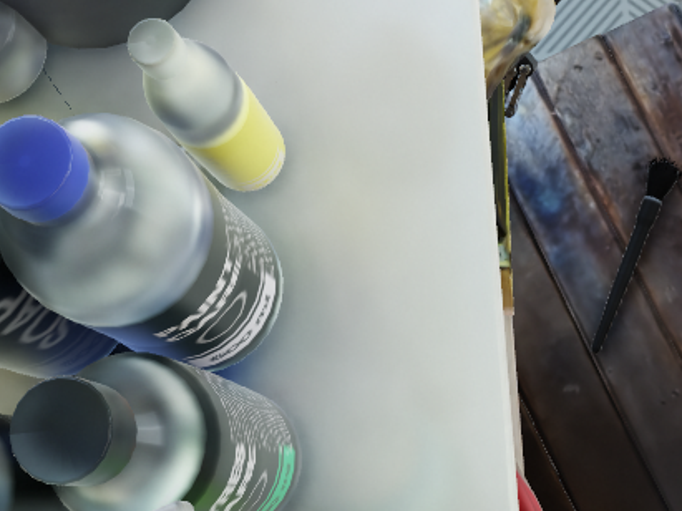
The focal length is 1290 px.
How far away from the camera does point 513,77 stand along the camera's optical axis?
1.207m

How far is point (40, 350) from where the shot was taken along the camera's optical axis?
0.594m

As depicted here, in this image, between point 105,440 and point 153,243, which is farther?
point 153,243

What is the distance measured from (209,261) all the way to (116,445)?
11.8 centimetres

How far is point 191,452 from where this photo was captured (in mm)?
465

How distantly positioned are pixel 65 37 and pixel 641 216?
730 millimetres

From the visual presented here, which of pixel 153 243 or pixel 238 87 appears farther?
pixel 238 87

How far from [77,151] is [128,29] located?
261 mm

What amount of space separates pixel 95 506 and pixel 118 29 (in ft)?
1.016

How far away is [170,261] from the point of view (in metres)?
0.487

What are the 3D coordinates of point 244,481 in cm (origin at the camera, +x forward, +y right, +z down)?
(52.4, -3.9, 9.3)

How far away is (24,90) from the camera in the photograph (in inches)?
27.55

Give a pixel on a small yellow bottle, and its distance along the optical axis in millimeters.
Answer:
[219, 133], 573 millimeters

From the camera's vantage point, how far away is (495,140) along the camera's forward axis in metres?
0.893

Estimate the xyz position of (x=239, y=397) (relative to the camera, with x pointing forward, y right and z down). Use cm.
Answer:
(54.0, -4.3, 6.0)

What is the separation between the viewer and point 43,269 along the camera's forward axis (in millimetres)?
472

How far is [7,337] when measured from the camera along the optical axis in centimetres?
55.8

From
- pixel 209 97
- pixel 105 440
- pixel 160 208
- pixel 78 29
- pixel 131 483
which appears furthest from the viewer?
pixel 78 29

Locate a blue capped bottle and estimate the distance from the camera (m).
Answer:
[211, 291], 0.538 m
